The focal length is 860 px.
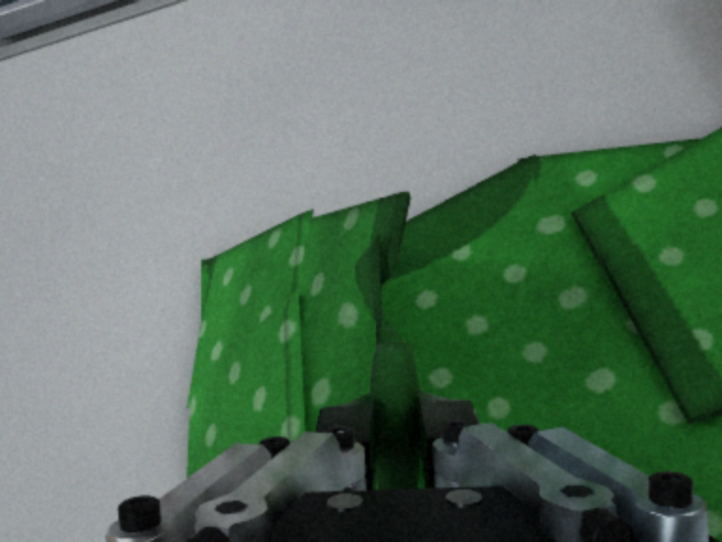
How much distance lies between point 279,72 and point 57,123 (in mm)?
136

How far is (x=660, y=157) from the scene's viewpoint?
1.136 feet

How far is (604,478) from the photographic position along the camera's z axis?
0.440ft

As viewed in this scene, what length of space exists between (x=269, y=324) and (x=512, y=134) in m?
0.151

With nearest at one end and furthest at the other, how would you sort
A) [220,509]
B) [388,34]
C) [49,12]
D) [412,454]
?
[220,509] → [412,454] → [388,34] → [49,12]

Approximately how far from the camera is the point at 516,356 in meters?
0.315

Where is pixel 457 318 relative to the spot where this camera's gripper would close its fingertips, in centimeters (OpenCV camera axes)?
(2.8, -1.8, 9.1)

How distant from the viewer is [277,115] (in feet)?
1.434

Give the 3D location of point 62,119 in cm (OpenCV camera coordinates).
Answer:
(-17.0, -8.6, 49.0)

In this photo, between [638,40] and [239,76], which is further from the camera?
[239,76]

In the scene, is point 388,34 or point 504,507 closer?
point 504,507

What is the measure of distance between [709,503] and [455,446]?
13.8cm

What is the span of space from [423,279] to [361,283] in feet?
0.284

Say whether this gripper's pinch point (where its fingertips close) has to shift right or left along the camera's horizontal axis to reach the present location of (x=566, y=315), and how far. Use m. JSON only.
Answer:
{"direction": "right", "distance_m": 0.067}

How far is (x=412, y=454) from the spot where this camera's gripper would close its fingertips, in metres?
0.024

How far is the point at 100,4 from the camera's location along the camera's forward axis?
1230mm

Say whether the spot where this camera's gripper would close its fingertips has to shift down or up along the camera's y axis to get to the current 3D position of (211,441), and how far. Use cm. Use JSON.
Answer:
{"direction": "down", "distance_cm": 2.7}

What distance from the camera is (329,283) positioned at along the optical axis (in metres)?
0.286

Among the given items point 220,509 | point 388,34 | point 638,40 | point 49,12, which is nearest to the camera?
point 220,509

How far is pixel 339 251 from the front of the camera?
289 millimetres

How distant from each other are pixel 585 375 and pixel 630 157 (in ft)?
0.332

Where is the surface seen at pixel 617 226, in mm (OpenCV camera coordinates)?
(99, -17, 328)

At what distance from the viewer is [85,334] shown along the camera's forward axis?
391mm

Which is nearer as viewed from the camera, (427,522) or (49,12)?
(427,522)

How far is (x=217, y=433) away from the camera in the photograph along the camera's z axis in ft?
1.034

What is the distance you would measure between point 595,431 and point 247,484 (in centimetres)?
18.2

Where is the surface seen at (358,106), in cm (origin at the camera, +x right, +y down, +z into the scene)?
(-0.1, -8.1, 42.3)
